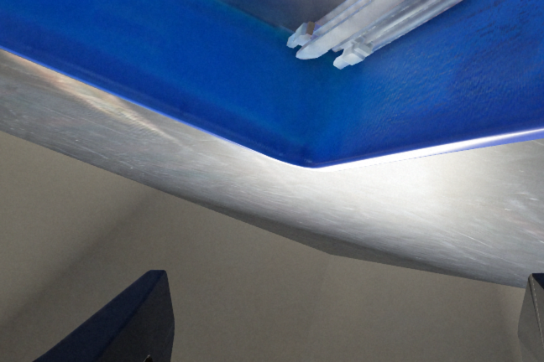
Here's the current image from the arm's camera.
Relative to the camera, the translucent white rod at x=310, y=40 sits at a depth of 449 mm.
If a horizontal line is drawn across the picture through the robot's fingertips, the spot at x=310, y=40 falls above it.
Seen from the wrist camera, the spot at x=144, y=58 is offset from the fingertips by 127 mm to the left.
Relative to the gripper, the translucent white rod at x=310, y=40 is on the left.
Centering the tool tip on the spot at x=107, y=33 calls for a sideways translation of 149 mm to the left.
